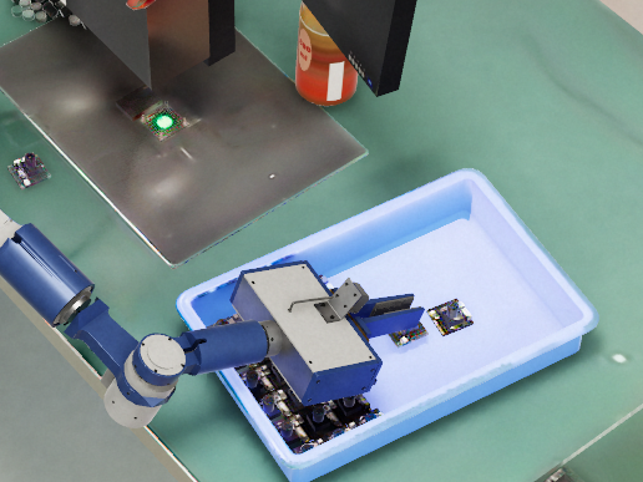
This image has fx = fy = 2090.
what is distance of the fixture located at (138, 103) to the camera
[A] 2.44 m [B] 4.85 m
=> A
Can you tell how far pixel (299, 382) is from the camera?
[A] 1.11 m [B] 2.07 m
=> B
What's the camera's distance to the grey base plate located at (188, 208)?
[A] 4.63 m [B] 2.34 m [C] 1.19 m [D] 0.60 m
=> B
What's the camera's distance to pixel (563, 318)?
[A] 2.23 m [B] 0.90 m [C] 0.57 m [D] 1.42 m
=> A
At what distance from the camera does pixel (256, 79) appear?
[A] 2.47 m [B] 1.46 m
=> A
